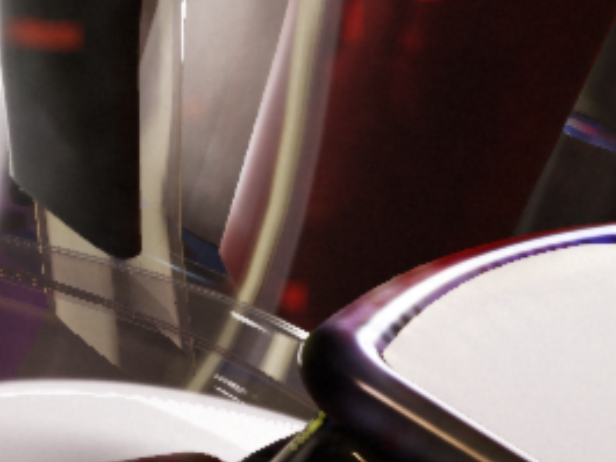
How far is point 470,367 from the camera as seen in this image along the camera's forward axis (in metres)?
0.430

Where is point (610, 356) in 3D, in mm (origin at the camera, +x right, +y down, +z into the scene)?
(29, 12, 450)

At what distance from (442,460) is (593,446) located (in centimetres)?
1.9

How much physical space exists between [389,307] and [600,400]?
2.2 centimetres

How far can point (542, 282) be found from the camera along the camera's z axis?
1.528ft

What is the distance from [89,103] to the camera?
0.760 m

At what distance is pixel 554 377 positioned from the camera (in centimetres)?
43.7

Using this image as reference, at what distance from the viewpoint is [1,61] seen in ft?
2.536

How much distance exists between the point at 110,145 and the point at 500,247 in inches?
11.75

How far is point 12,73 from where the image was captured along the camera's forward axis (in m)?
0.771

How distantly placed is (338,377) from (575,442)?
23 mm

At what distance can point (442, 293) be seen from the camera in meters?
0.449

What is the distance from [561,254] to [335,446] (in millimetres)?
69

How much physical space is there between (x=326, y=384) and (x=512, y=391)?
0.020m

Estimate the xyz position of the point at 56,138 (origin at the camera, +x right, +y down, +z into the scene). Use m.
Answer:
(-0.042, -0.015, 0.773)

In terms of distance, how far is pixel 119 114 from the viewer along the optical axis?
2.490 ft

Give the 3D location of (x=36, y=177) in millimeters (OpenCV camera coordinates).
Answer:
(-46, -9, 787)

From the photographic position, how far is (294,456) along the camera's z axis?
420 mm
